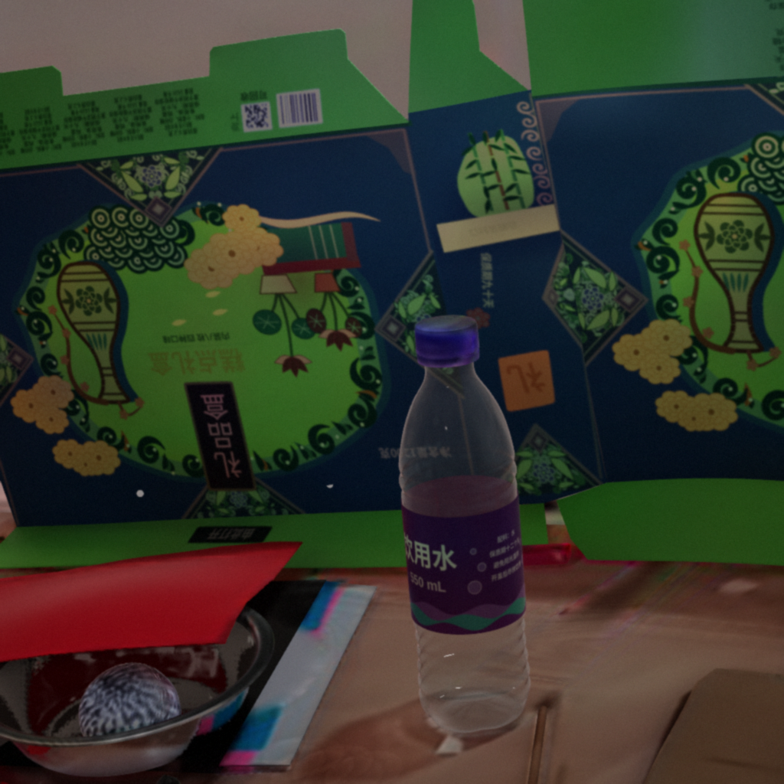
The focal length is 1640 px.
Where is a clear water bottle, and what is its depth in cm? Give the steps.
Position in the image: (439, 503)
Opposite edges: (405, 552), (522, 543)
Apparent span = sqrt((522 - 405)^2 + (552 - 543)^2) = 117 px
Physical span ≈ 6.2 cm
Depth = focal length * physical span / apparent span = 1640 * 6.2 / 117 = 86.9 cm
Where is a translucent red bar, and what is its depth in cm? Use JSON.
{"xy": [563, 550], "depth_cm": 107.0}
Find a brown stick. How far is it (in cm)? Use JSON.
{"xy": [542, 720], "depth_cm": 89.0}
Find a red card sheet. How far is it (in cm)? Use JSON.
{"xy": [74, 622], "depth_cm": 96.0}
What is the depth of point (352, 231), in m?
1.062
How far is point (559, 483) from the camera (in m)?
1.117
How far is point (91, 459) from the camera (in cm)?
119.9
